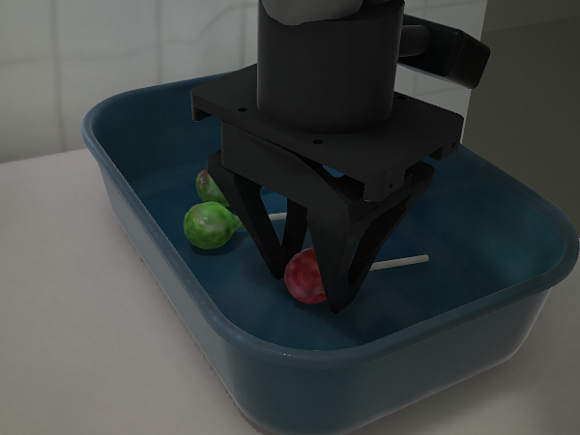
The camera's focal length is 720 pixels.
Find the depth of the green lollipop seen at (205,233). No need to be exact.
I'd estimate 0.38 m.

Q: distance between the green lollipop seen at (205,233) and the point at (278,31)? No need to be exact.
Looks like 0.14 m.

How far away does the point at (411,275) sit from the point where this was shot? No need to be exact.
Maybe 0.38 m.

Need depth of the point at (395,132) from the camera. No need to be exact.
The depth is 0.28 m.

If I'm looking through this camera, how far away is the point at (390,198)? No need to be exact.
It's about 0.30 m away.

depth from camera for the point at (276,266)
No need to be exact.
Estimated at 0.36 m.

